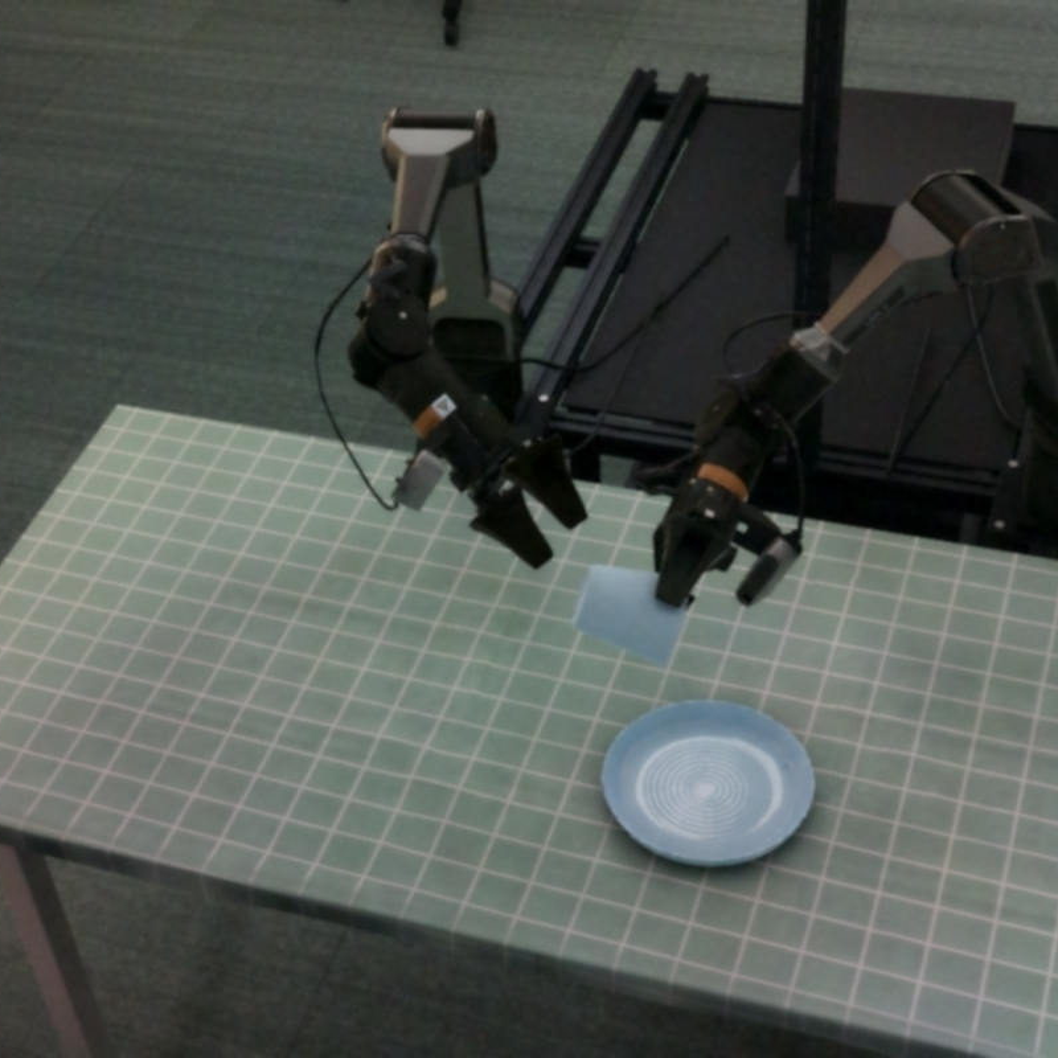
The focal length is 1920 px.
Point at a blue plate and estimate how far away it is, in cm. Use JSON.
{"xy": [720, 791], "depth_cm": 170.1}
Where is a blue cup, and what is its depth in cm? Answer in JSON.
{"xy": [624, 615], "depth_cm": 156.8}
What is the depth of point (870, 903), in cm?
160.0
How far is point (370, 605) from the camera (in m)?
1.936
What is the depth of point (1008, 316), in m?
2.184
